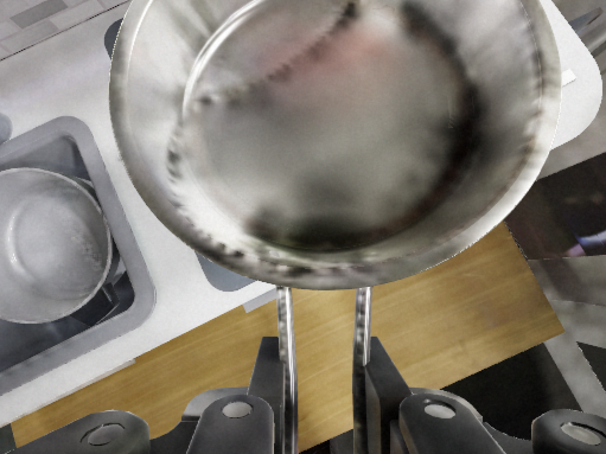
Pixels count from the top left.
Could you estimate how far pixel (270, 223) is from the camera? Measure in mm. 110 mm
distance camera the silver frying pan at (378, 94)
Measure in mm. 115 mm
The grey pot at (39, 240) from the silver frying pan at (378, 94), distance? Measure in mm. 345 mm
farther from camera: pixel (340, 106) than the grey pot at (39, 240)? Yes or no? No
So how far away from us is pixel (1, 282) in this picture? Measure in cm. 28.8 cm
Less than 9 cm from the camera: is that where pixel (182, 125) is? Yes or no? No
